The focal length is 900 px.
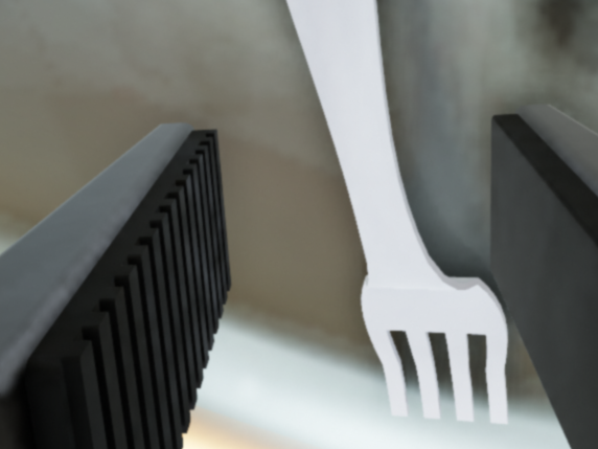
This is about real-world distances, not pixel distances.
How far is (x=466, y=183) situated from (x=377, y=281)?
0.79 inches

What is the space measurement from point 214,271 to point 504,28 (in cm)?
4.7

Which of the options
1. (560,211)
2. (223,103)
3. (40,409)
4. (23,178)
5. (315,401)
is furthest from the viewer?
(315,401)

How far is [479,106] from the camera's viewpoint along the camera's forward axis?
123mm

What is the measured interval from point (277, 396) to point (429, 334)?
0.037 meters

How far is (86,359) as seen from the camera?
5.2 centimetres

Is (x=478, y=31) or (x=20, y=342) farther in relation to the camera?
(x=478, y=31)

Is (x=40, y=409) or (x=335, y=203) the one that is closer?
(x=40, y=409)

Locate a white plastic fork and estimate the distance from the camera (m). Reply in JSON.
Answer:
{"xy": [345, 55], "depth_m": 0.102}

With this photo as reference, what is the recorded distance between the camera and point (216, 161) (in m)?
0.108

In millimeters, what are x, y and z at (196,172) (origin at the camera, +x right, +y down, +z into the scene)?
(-11, -5, 93)

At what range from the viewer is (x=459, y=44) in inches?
4.58

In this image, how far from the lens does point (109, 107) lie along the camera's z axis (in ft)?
0.475

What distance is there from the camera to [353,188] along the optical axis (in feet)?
0.386

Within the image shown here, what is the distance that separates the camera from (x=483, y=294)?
14.6 centimetres

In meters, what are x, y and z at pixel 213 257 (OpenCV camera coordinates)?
(-0.010, 0.004, 0.103)

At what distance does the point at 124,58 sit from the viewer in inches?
5.33
